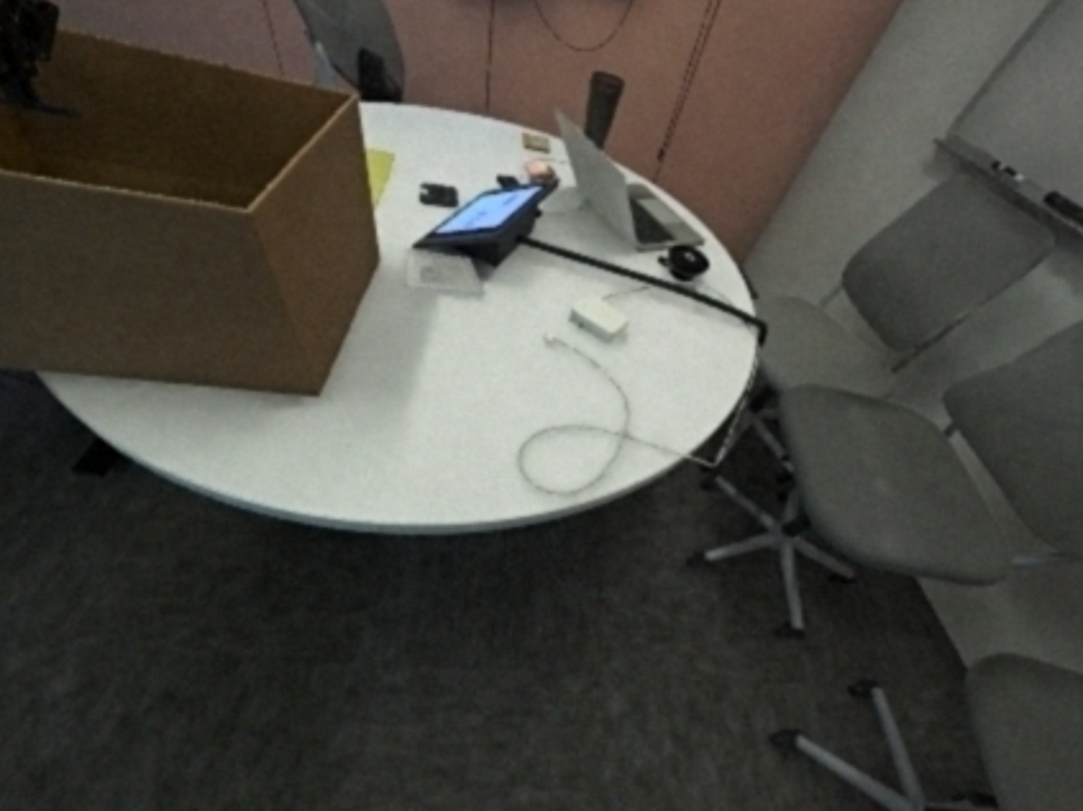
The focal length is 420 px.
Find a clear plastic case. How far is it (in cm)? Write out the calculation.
Position in the image: (418, 280)
Endpoints: (404, 269), (478, 277)
Size in pixels = sqrt((478 - 404)^2 + (277 - 269)^2) = 74 px
True size: about 13.4 cm
Distance = focal length * true size / size in pixels = 420 * 13.4 / 74 = 76.1 cm
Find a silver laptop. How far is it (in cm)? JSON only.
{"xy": [656, 223], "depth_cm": 107.4}
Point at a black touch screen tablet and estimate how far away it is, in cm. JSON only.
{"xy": [503, 223], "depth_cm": 76.9}
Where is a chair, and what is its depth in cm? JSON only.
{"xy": [946, 285], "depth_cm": 120.6}
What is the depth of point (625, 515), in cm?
138.8
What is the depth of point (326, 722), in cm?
93.0
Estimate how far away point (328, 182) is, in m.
0.54
